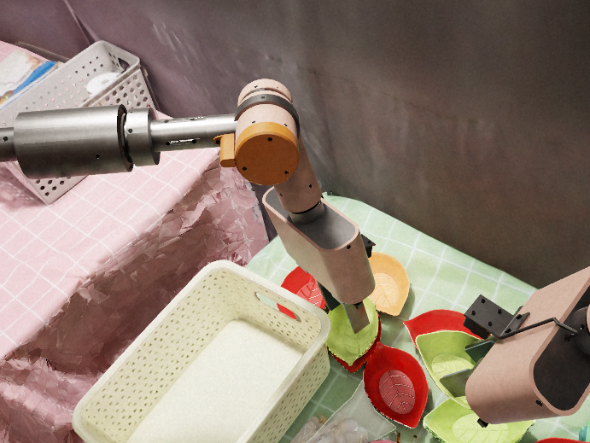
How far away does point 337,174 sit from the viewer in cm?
98.4

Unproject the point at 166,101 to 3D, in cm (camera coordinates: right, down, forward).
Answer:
(-23.5, -22.1, 123.6)

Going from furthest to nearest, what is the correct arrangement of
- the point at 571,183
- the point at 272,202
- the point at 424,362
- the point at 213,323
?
1. the point at 213,323
2. the point at 272,202
3. the point at 571,183
4. the point at 424,362

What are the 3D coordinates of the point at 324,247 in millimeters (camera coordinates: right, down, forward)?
(29, 25, 655)

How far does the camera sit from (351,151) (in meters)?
0.915

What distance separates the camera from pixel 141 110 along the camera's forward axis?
0.580 metres

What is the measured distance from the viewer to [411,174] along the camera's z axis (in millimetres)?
854

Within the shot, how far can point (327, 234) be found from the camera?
66.8 cm

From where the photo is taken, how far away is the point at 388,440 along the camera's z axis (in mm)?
759

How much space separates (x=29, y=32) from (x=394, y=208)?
984 mm

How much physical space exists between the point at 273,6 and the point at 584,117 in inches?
15.29

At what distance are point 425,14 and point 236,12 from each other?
30.8 centimetres

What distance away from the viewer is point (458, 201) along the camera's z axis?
82.5 cm

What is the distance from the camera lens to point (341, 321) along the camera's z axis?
0.856 meters

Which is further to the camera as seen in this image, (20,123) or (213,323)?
(213,323)

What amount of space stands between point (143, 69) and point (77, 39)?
21.7 centimetres

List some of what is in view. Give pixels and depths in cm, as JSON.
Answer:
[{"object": "cream plastic basket", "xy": [152, 409], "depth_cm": 85.2}]

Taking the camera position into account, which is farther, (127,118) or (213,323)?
(213,323)
